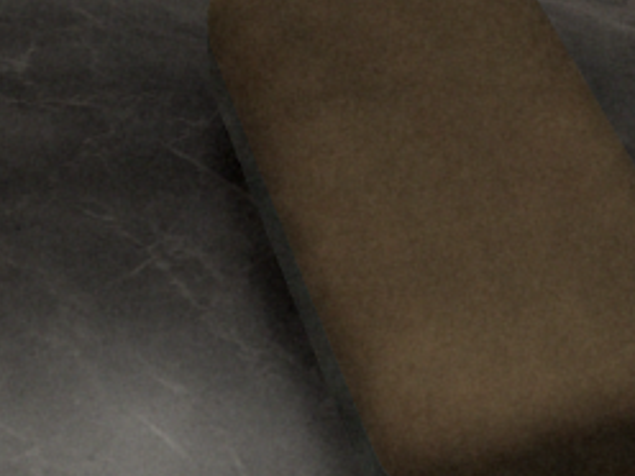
Tell me how far into the scene the beige oblong case at column 498, row 351 sits, measured from the camera. Round it. Reply in plain English.
Depth: 42 cm.
Which is nearer to the camera, would you say: the spot at pixel column 587, row 103 or the spot at pixel column 160, row 83? Reply in plain English.
Going with the spot at pixel column 587, row 103.
From this vantage point, how far off is the spot at pixel column 431, row 300? Round it. Reply in plain English.
43 cm or so.
How far does the spot at pixel column 464, row 211 lie from the point of view of this shot? Round it. Reply in plain English.
The camera is 44 cm from the spot at pixel column 464, row 211.
Camera-to-spot at pixel column 410, row 65 range? Round it. Reply in plain English.
The spot at pixel column 410, row 65 sits about 48 cm away.
What is the Euclidean distance between the spot at pixel column 587, row 103 and the beige oblong case at column 498, row 351? Round it. Reply in plain English.
Roughly 8 cm in a straight line.
What distance separates the spot at pixel column 354, row 333 from the camera? Round it. Reply in plain English.
Looks like 43 cm.
depth of the spot at pixel column 285, row 229
Round it. Reply in plain English.
I'd estimate 47 cm.
